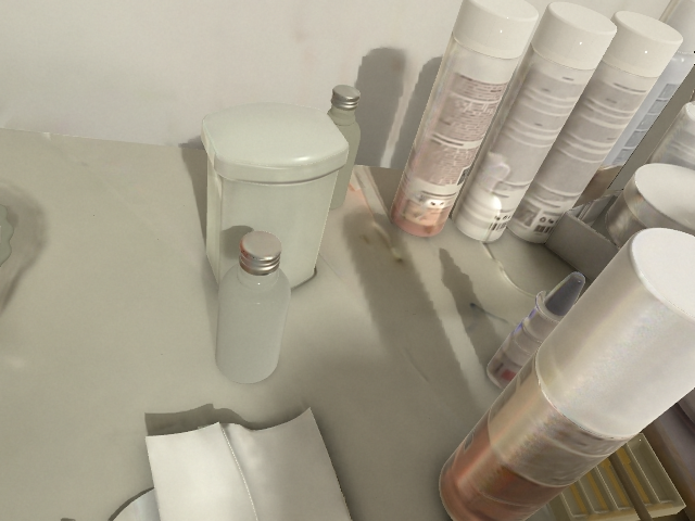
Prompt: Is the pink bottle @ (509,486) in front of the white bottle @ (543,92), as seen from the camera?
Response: yes

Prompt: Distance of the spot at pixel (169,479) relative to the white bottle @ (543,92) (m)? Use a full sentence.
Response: The distance of the white bottle @ (543,92) from the spot at pixel (169,479) is about 0.325 m.

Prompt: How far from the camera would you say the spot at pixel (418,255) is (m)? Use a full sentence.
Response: Relative to the camera, the spot at pixel (418,255) sits at a depth of 0.423 m.

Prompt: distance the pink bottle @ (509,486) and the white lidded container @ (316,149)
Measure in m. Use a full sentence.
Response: The segment joining the pink bottle @ (509,486) and the white lidded container @ (316,149) has a length of 0.199 m.

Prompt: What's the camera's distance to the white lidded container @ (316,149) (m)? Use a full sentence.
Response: The white lidded container @ (316,149) appears at a camera distance of 0.299 m.

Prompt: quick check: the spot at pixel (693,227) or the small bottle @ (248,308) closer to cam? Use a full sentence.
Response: In this photo, of the spot at pixel (693,227) and the small bottle @ (248,308), the one closer to the camera is the small bottle @ (248,308).

